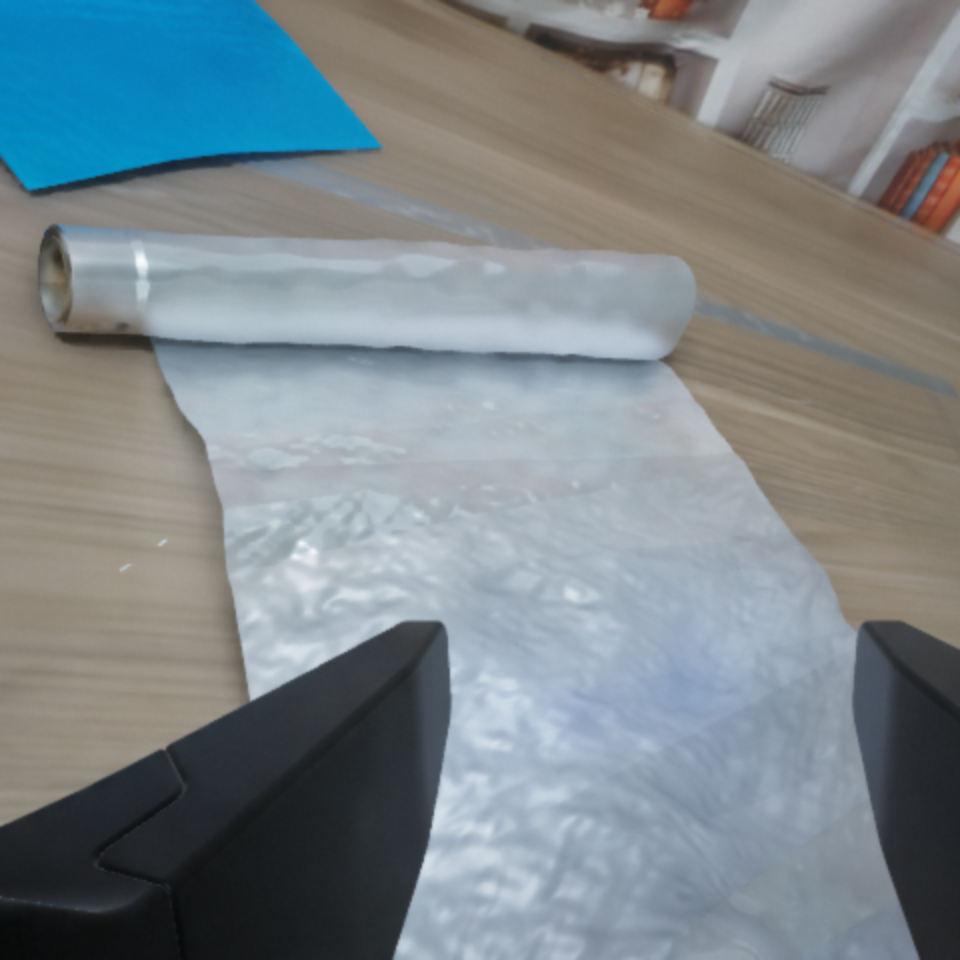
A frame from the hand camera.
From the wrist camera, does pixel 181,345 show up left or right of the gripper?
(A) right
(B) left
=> B
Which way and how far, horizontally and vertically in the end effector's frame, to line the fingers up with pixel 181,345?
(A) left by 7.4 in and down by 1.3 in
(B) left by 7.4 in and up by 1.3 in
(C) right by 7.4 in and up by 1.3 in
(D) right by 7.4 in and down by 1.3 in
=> A
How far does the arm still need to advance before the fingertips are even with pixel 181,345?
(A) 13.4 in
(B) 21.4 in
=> A
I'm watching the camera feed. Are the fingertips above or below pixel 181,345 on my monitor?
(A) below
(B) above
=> A
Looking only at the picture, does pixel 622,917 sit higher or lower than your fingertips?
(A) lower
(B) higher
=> A
